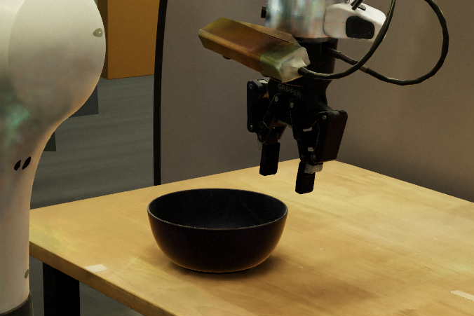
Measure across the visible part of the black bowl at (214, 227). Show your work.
Real size ≈ 15.5 cm
Edge pixels: (152, 231), (283, 231)
Apparent size = 283 - 152 = 131 px
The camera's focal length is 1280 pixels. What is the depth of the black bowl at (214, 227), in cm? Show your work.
Distance = focal length * real size / apparent size = 1280 * 15.5 / 131 = 151.5 cm
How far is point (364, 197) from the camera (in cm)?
186.0
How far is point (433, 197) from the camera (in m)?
1.870
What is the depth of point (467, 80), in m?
1.832
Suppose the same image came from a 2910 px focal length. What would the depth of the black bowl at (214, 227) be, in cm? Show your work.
Distance = focal length * real size / apparent size = 2910 * 15.5 / 131 = 344.3 cm
